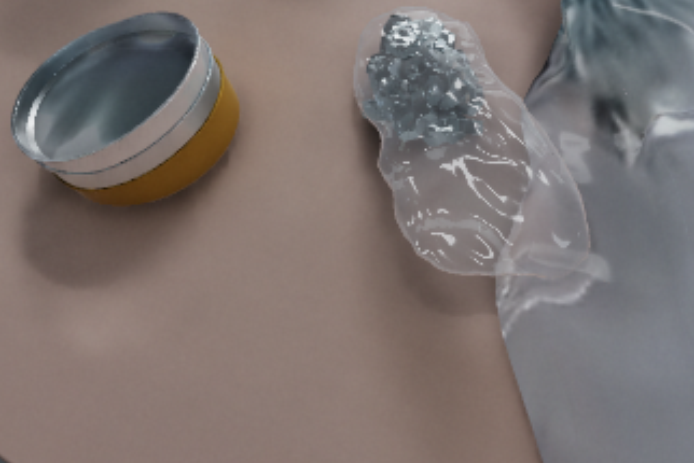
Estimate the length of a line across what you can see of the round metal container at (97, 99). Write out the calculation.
True span ≈ 8.7 cm
Edge pixels: (15, 141), (204, 47)
Span in the image = sqrt((204 - 15)^2 + (141 - 47)^2) = 211 px
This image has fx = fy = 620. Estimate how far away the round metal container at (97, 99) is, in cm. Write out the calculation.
Distance = focal length * true span / span in the image = 620 * 8.7 / 211 = 25.6 cm
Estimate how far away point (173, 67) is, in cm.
26.9
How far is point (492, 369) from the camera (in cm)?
20.4
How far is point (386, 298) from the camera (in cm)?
22.4
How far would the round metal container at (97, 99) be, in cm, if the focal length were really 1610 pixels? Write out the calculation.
Distance = focal length * true span / span in the image = 1610 * 8.7 / 211 = 66.4 cm
